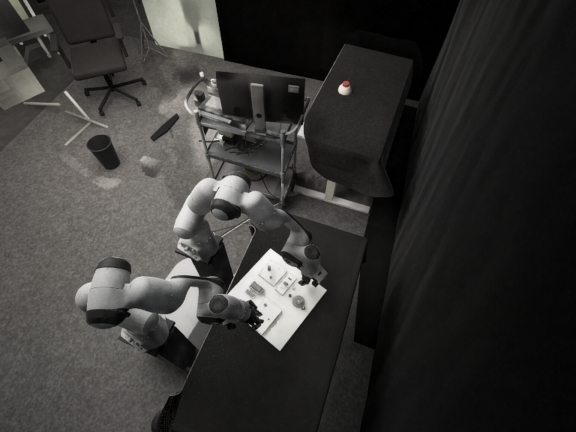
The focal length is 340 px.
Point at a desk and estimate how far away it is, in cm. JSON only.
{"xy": [346, 157], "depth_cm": 238.5}
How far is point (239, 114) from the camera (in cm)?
231.9
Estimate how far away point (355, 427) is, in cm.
214.3
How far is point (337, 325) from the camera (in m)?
1.689
